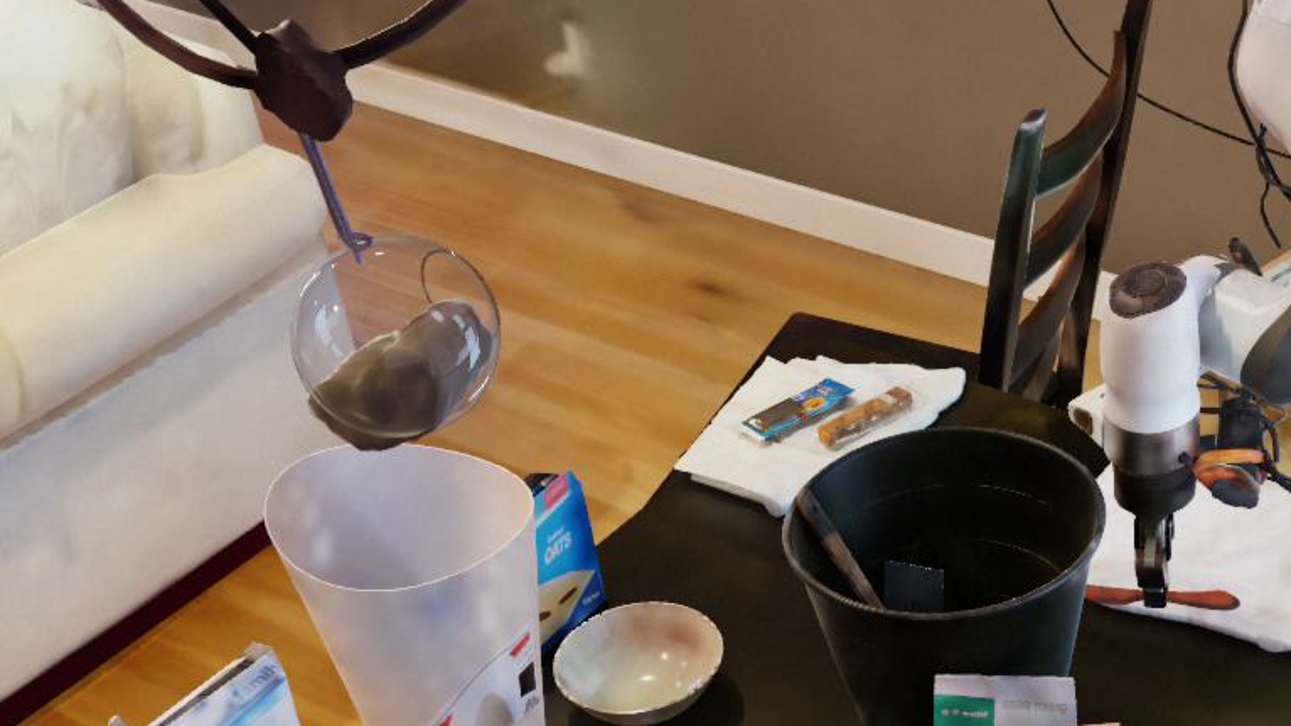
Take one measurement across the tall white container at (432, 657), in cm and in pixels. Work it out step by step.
Physical span ≈ 18.8 cm
Edges: (323, 642), (539, 630)
Span in the image = √((539 − 323)² + (642 − 630)²) = 216 px
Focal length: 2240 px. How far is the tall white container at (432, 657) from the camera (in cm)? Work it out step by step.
Distance from the camera = focal length × physical span ÷ span in the image = 2240 × 18.8 ÷ 216 = 195.0 cm
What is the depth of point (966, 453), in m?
2.051
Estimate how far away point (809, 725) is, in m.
2.159
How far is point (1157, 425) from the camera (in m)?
1.992
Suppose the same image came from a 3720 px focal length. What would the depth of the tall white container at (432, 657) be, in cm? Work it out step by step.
Distance from the camera = focal length × physical span ÷ span in the image = 3720 × 18.8 ÷ 216 = 323.8 cm
